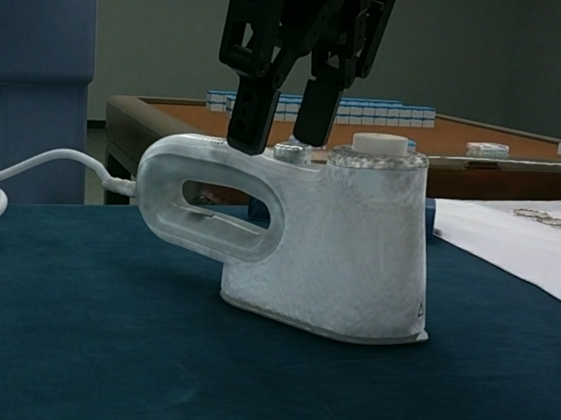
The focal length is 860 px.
Please tell me the depth of the white steamer power cord located at column 101, row 170 as seen from the camera. Use cm. Leave out the unit.

57.0

Please tell me the depth of the white handheld steamer located at column 354, row 236 as seen from the camera. Use cm. Leave out the unit.

45.0

Please tell me the depth of point column 219, row 400 as seen from the camera. Use cm. Leave out the unit.

36.9

